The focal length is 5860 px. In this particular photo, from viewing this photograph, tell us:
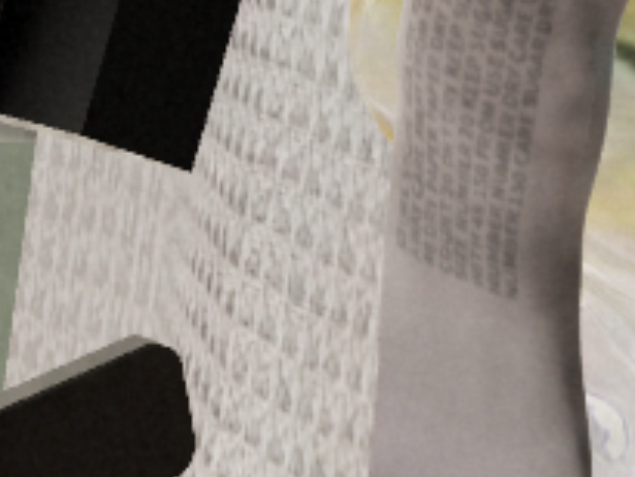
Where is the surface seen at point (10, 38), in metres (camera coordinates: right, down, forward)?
(-0.036, -0.023, 0.687)

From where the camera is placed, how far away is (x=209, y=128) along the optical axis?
1170 mm

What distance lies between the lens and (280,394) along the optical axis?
1150 millimetres

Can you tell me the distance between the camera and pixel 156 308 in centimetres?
118.2

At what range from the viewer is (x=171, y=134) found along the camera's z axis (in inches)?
27.37

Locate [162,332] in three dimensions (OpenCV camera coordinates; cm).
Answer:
(-3.1, 1.9, 118.1)

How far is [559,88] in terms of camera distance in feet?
2.73

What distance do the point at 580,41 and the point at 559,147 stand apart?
16mm

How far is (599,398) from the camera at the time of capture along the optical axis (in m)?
1.03

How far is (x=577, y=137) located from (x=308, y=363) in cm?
31.5

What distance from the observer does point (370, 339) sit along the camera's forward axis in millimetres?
1128

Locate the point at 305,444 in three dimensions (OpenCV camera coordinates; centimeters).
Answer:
(-0.2, 4.0, 114.3)

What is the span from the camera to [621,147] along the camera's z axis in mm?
985

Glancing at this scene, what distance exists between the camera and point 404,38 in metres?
0.86
